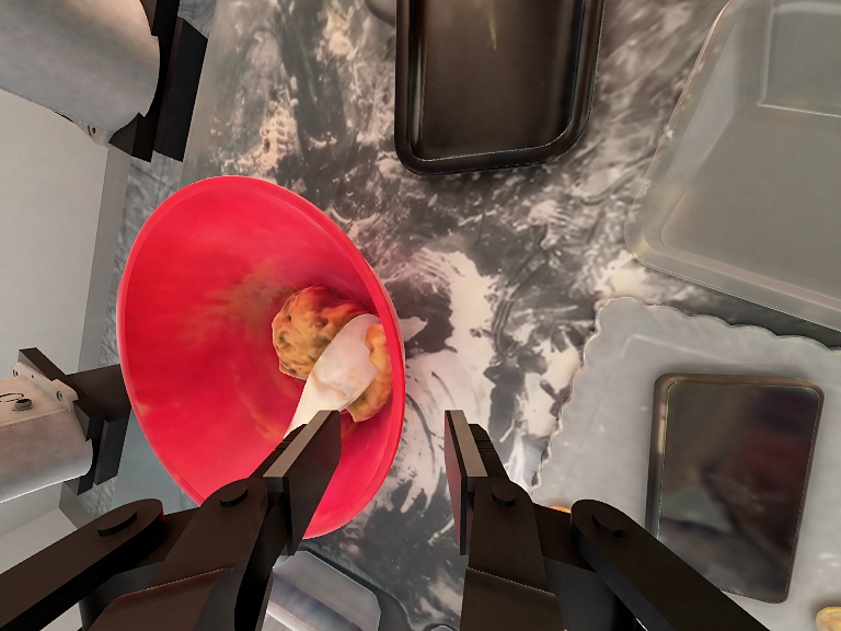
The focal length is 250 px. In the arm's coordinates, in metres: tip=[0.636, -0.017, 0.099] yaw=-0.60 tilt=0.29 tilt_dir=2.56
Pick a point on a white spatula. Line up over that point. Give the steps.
White spatula: at (341, 375)
Spot straight below the gripper: (451, 351)
Offset right in the picture ≈ -0.079 m
Offset up in the picture ≈ -0.013 m
Picture right, in the arm's axes = (cos(yaw), sin(yaw)) = (cos(-0.60), sin(-0.60)) = (0.825, -0.565)
Picture up, in the arm's axes = (-sin(yaw), cos(yaw)) = (0.565, 0.825)
Move = offset right × picture right + offset up × picture up = -0.079 × (0.825, -0.565) + (-0.013) × (0.565, 0.825) = (-0.073, 0.034) m
Goal = tip + move = (0.636, -0.017) + (-0.073, 0.034) = (0.563, 0.017) m
Length of the move = √((-0.073)² + 0.034²) = 0.081 m
Lined up before moving (within 0.02 m)? 0.081 ≥ 0.02, so no
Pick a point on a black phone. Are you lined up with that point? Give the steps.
Black phone: at (702, 495)
Spot straight below the gripper: (451, 351)
Offset right in the picture ≈ 0.173 m
Offset up in the picture ≈ -0.081 m
Picture right, in the arm's axes = (cos(yaw), sin(yaw)) = (cos(-0.60), sin(-0.60)) = (0.825, -0.565)
Picture up, in the arm's axes = (-sin(yaw), cos(yaw)) = (0.565, 0.825)
Move = offset right × picture right + offset up × picture up = 0.173 × (0.825, -0.565) + (-0.081) × (0.565, 0.825) = (0.097, -0.165) m
Goal = tip + move = (0.636, -0.017) + (0.097, -0.165) = (0.733, -0.182) m
Length of the move = √(0.097² + (-0.165)²) = 0.191 m
Lined up (within 0.02 m)? 0.191 ≥ 0.02, so no
